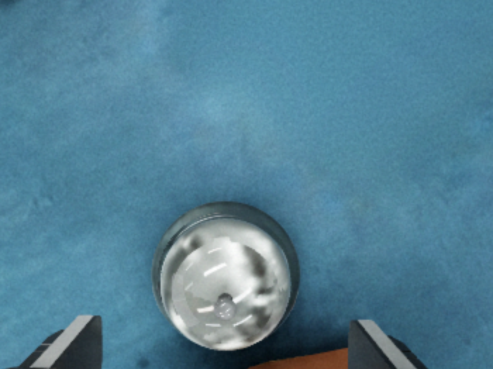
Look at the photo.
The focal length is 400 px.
- Is it a move to the right to line the TCP up with the point at (358, 248)?
= Yes.
- Along the approach vector, what's the offset from the TCP to the silver dome call bell in centimetres? Round it. Digits only.
= 4
- How much approach distance remains between the fingertips and the point at (358, 248) in centimetres? Round it. Digits only.
= 8
